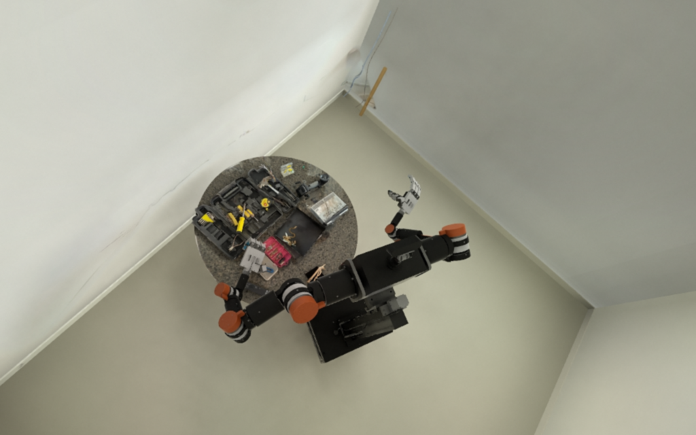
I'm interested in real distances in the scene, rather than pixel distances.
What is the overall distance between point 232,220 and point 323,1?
1322 millimetres

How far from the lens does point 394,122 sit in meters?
3.589

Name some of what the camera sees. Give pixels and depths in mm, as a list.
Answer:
- black tool case (214, 230): 2208 mm
- silver car radio (321, 212): 2389 mm
- black tray (303, 223): 2384 mm
- pink organizer box (275, 266): 2227 mm
- black phone mount (323, 179): 2482 mm

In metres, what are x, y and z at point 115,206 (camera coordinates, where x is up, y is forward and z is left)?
(0.052, 1.940, 1.149)

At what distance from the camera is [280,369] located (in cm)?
274.7

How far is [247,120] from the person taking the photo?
8.079ft

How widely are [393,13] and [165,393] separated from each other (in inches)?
118.90

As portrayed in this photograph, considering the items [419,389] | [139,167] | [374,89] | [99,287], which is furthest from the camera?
[374,89]

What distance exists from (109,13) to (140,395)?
2.254 metres

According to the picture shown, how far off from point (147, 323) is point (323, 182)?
151.4 cm

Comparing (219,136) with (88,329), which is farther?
(88,329)

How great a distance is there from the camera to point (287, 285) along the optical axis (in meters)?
1.759

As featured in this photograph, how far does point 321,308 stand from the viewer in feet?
8.535

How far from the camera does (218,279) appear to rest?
2.135 m

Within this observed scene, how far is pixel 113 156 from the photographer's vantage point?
5.392 ft

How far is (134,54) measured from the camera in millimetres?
1337

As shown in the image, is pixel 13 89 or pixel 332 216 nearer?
pixel 13 89

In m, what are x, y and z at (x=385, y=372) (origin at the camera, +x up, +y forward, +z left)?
(-1.161, 2.940, -0.278)
